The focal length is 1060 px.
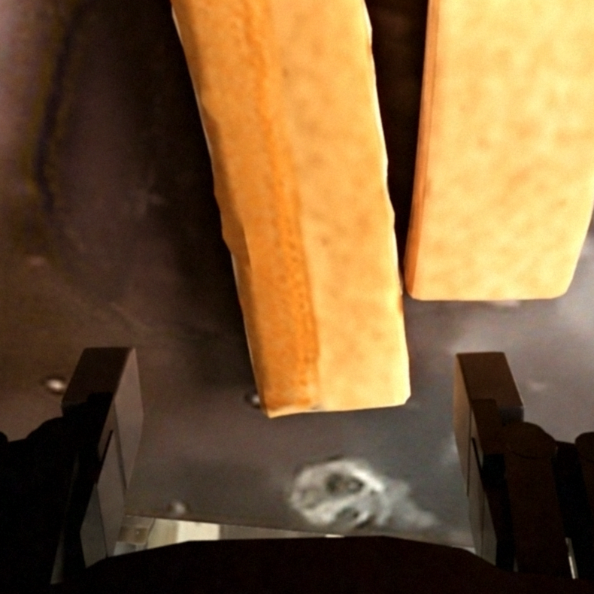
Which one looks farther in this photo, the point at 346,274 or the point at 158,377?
the point at 158,377

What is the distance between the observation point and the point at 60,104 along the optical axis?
0.227m

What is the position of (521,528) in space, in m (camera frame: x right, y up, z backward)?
(0.029, -0.030, -0.140)

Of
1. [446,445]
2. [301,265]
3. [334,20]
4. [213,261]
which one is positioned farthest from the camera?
[446,445]

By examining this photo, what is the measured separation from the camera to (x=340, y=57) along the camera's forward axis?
0.200 metres

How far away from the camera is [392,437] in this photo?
28.1 cm

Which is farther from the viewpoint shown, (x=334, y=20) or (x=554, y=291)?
(x=554, y=291)

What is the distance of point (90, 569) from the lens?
0.130 m

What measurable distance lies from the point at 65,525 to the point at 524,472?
6.3 centimetres

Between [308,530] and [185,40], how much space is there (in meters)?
0.153

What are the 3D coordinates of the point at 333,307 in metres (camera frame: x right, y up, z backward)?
(0.008, -0.002, -0.234)

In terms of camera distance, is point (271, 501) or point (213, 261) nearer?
point (213, 261)

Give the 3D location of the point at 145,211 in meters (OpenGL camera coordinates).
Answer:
(-0.034, 0.019, -0.242)

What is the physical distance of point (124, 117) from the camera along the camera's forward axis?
0.228m

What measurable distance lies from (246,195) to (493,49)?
58 millimetres

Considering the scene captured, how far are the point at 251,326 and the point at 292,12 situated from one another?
0.075 meters

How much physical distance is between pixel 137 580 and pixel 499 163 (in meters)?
0.122

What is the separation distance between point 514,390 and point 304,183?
0.228 feet

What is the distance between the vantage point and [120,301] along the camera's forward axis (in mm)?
256

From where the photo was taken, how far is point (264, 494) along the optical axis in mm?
292

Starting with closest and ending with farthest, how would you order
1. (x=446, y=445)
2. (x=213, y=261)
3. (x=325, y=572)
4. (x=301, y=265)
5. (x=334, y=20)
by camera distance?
(x=325, y=572) → (x=334, y=20) → (x=301, y=265) → (x=213, y=261) → (x=446, y=445)

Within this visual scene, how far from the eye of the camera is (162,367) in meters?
0.267

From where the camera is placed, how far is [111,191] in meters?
0.239
